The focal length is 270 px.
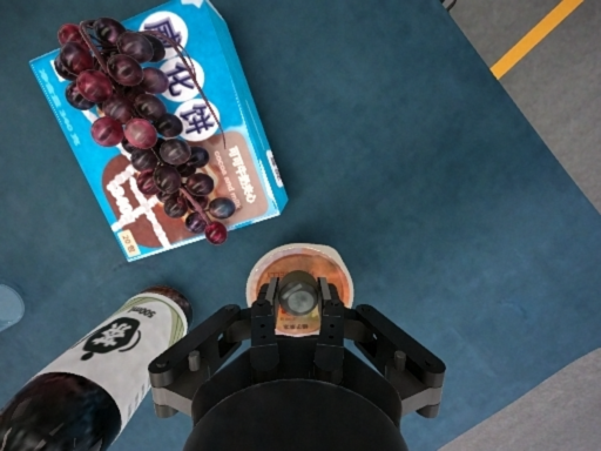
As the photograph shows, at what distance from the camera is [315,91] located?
23.9 centimetres

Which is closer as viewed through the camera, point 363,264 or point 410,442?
point 363,264

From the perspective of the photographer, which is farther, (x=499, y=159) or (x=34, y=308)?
(x=34, y=308)

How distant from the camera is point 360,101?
0.24 meters

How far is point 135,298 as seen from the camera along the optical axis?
256mm

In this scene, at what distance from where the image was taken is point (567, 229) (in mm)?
267

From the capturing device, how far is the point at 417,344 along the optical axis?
0.13m

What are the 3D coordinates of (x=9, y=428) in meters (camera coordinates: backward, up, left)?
(-0.141, -0.108, 0.155)

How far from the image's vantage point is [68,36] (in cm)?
16.8

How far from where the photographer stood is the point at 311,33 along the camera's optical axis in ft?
0.75

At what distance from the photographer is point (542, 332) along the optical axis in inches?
11.62

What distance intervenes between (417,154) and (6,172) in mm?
398

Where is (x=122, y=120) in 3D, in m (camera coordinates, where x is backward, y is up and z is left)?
(-0.172, 0.068, 0.116)

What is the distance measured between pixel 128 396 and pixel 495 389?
0.38 m

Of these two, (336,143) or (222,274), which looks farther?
(222,274)

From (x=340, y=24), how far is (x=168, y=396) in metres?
0.29

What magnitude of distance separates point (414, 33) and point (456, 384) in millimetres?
372

